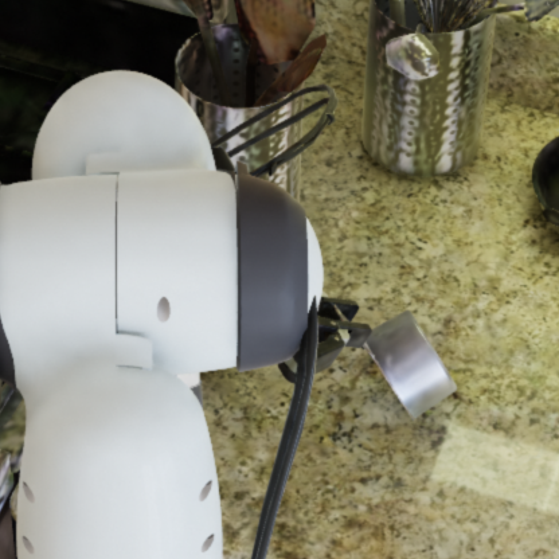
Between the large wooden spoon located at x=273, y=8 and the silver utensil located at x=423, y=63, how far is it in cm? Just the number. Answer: 15
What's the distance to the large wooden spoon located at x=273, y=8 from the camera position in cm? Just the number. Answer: 195
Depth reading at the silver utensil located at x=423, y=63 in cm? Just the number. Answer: 190
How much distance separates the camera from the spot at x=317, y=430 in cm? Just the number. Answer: 191
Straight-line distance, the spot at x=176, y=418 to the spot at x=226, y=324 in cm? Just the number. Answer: 6
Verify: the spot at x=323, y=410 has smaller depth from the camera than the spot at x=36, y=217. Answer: No.
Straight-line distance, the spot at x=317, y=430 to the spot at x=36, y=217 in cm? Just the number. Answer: 78
